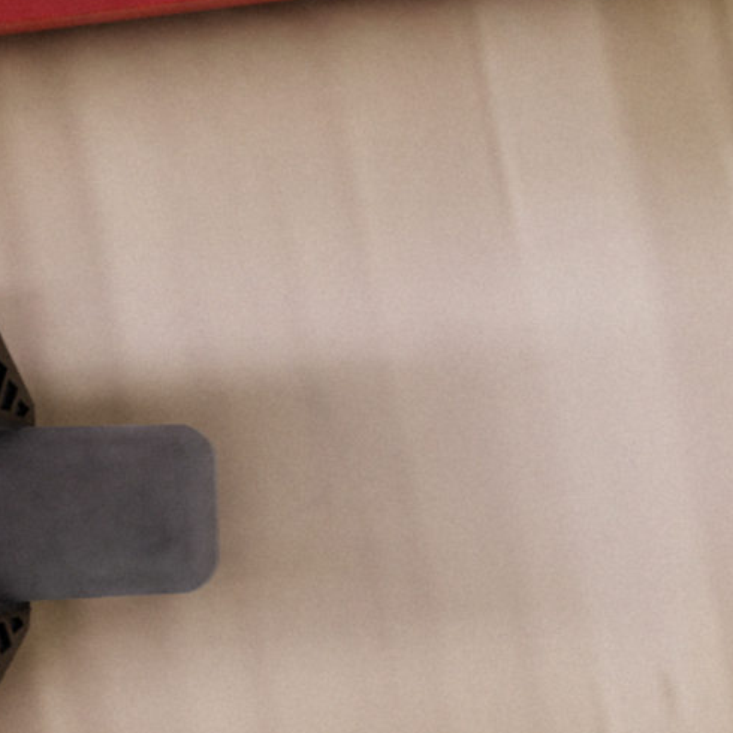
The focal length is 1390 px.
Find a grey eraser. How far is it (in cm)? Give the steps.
Location: (68, 518)
Edge pixels: (65, 426), (68, 599)
Apparent span = √((68 − 65)² + (599 − 426)²) = 173 px
True span ≈ 2.5 cm
Distance from the camera = focal length × true span ÷ apparent span = 1390 × 2.5 ÷ 173 = 20.1 cm
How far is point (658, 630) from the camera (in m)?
0.254
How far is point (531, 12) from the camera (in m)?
0.260
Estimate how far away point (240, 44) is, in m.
0.257
